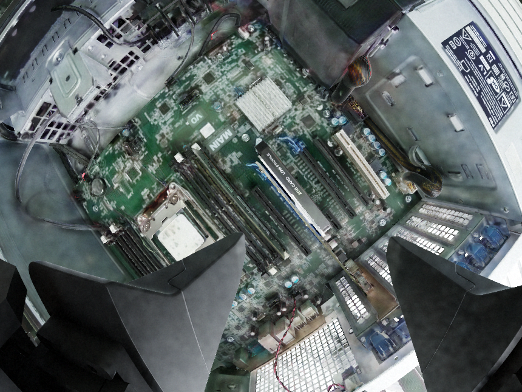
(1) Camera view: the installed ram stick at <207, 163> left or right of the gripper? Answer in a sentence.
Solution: The installed ram stick lies to the gripper's left.
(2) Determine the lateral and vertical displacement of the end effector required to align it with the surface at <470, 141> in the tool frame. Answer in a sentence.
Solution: The planar move that aligns the end effector with the surface at <470, 141> is 111mm right and 42mm up.
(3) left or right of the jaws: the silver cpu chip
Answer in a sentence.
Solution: Relative to my fingers, the silver cpu chip is on my left.
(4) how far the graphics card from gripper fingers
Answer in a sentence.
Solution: From the end effector fingertips to the graphics card it is 92mm.
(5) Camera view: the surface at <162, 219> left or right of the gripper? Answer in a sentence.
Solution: The side of the gripper that the surface at <162, 219> is on is the left.
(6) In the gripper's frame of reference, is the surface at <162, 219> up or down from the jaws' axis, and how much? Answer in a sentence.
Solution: The up/down offset of the surface at <162, 219> from the tool axis, in gripper coordinates, is 50mm down.
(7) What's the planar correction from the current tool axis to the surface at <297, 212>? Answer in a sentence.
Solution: To center the surface at <297, 212> on the tool axis, the gripper moves 10mm left and 21mm down.
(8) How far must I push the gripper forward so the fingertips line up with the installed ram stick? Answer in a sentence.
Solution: Moving straight along its axis, the tool tip reaches the level of the installed ram stick after 136mm.
